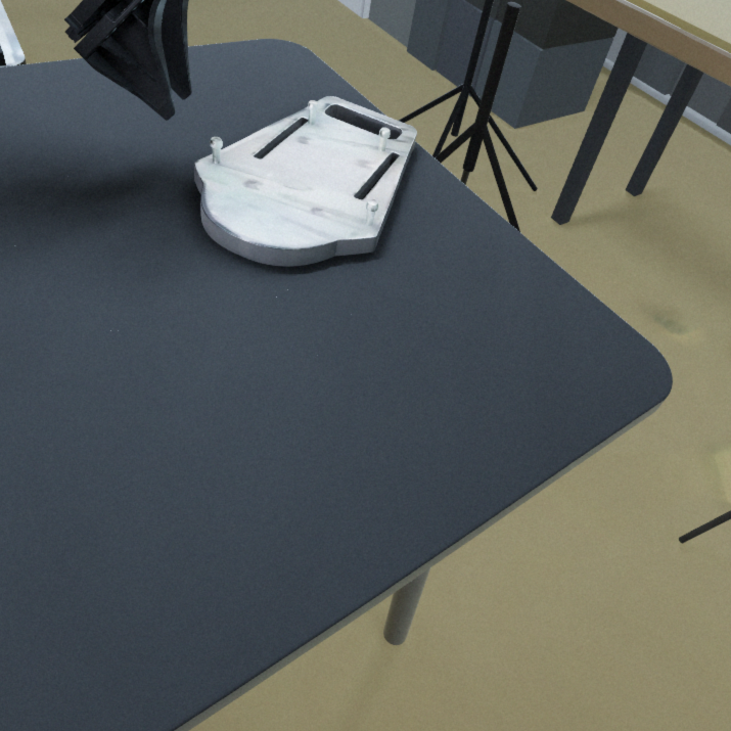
Query: Is the distance from the camera to the point at (144, 527) smaller than the distance from the camera to the base plate near (247, 200)?
A. Yes B. No
Result: A
Query: What's the z-distance of the point at (264, 397) from the camera?
A. 73.5 centimeters B. 21.7 centimeters C. 32.6 centimeters D. 48.9 centimeters
Result: D
Query: distance from camera to the point at (377, 363)?
A. 16.2 centimeters B. 29.2 centimeters C. 94.8 centimeters D. 52.6 centimeters
Result: D
Query: Estimate the distance that separates the point at (144, 527) and the base plate near (247, 200).
A. 55.5 centimeters B. 31.3 centimeters C. 98.3 centimeters D. 174.1 centimeters
Result: B
Query: Give me the depth of the point at (6, 712).
A. 70.7 centimeters B. 34.2 centimeters
Result: B
Query: From this vantage point, how far off is the point at (422, 267)?
A. 309.3 centimeters B. 105.0 centimeters C. 180.3 centimeters D. 61.2 centimeters
Result: D
Query: Range to the point at (188, 466)?
A. 104.0 centimeters B. 44.4 centimeters C. 67.9 centimeters D. 159.2 centimeters
Result: B
Query: Find the depth of the point at (405, 471).
A. 46.4 centimeters B. 10.2 centimeters C. 21.8 centimeters
Result: A
